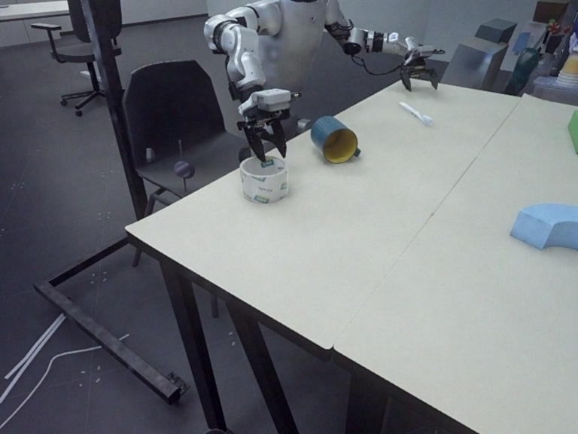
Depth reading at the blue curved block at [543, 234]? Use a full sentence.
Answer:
The z-distance from the camera to the blue curved block at [543, 234] is 23.5 inches.
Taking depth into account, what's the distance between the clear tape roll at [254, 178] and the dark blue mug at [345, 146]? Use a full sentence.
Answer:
A straight line from the clear tape roll at [254, 178] to the dark blue mug at [345, 146] would be 11.3 inches long.
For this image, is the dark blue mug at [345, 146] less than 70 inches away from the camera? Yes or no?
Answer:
Yes
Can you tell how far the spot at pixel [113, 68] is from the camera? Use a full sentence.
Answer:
The estimated depth of the spot at pixel [113, 68] from the camera is 55.5 inches.
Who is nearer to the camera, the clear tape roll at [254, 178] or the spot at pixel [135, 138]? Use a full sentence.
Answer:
Between the spot at pixel [135, 138] and the clear tape roll at [254, 178], the nearer to the camera turns out to be the clear tape roll at [254, 178].
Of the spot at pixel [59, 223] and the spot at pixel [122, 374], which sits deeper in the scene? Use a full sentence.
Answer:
Seen from the camera, of the spot at pixel [59, 223] and the spot at pixel [122, 374] the further one is the spot at pixel [59, 223].
